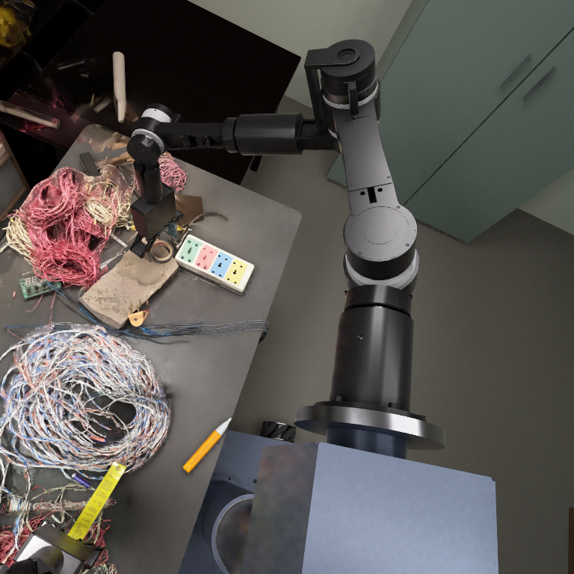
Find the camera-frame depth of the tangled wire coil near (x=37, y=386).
About 0.90 m.

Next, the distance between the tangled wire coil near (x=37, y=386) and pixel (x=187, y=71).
About 1.13 m.

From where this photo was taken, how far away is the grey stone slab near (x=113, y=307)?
About 1.02 m.

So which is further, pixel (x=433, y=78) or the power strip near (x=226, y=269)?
Pixel (x=433, y=78).

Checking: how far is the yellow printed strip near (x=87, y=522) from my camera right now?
About 0.84 m.

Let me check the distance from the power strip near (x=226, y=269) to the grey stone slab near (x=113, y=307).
About 0.30 m.

